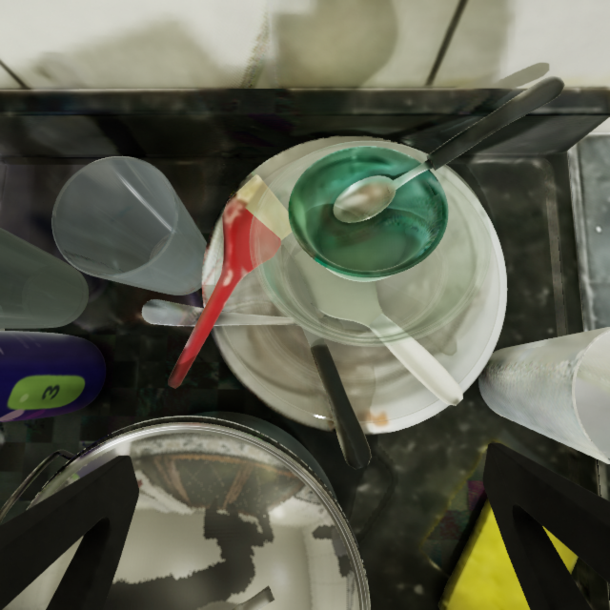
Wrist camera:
Looking at the white handled cutlery and the black handled spoon near [361, 205], the one closer to the robot's fingers is the white handled cutlery.
Moving straight along its axis, the tool tip reaches the level of the utensil near [158, 315] after 0.194 m.
Taken left-right from the claw, the drinking cup near [145, 234] is located 0.151 m to the left.
